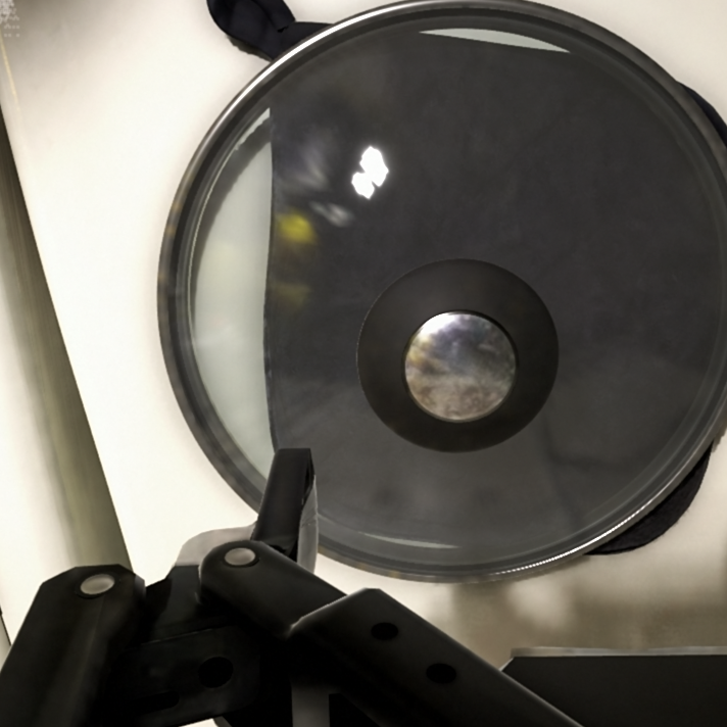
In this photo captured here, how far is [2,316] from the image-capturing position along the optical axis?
0.862ft

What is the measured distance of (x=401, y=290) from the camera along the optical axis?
21.2 centimetres

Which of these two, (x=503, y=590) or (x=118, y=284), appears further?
(x=503, y=590)

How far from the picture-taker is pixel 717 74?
26.7 cm

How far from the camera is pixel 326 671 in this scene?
0.089 m

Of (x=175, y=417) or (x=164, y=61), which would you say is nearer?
(x=164, y=61)

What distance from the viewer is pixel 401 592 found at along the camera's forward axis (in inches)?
11.91

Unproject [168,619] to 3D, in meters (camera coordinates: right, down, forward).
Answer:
(-0.026, 0.034, 0.109)

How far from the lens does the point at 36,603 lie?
10.3 centimetres

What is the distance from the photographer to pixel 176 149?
0.856ft

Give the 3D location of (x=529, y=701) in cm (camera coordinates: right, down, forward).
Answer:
(1.6, 3.3, 7.9)

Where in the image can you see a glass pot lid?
[446, 394]

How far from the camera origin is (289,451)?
152 mm

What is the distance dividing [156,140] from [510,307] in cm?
12.8

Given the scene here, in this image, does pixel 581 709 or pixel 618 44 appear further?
pixel 618 44

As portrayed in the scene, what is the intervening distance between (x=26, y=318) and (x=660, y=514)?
0.755ft

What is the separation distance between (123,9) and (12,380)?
4.79 inches
